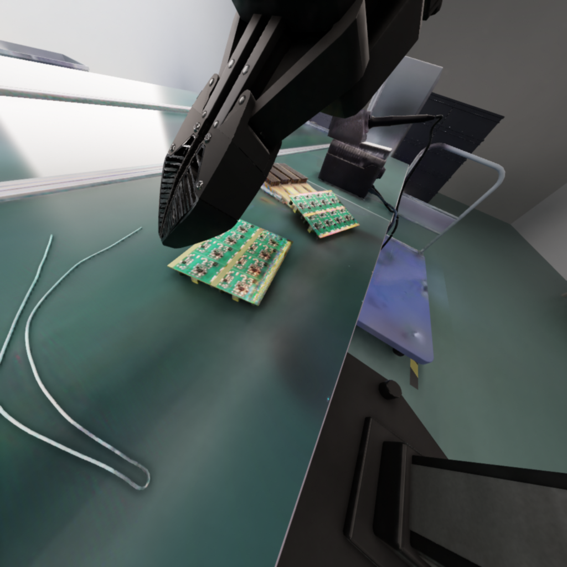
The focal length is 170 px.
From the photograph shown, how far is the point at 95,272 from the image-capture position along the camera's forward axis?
0.162 meters

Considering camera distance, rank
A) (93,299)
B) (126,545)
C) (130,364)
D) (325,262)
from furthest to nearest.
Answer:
(325,262) > (93,299) > (130,364) > (126,545)

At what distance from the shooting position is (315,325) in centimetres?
18.5

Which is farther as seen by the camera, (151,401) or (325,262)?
(325,262)

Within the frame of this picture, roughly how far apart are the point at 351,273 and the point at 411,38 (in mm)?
209

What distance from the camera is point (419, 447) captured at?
0.532 meters

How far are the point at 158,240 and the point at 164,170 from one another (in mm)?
120

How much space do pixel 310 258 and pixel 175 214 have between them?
0.186 m

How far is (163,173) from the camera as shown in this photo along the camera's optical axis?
0.113 meters

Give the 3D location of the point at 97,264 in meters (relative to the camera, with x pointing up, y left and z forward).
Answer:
(0.018, 0.179, 0.168)

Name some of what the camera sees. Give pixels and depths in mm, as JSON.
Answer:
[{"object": "circuit panel", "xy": [253, 247], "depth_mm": 220}, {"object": "soldering station", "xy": [358, 166], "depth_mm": 447}, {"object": "soldering iron stand", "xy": [339, 131], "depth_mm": 435}]

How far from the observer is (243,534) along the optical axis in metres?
0.091

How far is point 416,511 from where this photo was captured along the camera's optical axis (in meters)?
0.347

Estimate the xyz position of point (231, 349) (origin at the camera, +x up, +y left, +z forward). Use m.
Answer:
(-0.056, 0.045, 0.149)

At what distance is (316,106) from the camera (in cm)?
7.9

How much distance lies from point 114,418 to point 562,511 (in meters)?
0.505

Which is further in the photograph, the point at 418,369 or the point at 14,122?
the point at 418,369

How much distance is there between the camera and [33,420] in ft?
0.323
